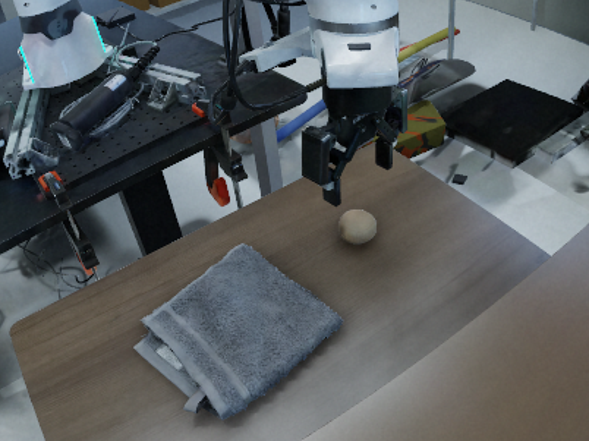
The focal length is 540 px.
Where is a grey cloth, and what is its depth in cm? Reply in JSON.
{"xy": [192, 334], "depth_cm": 59.4}
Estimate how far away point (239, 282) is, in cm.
62.9
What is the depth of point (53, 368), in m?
0.610
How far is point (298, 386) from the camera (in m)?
0.542
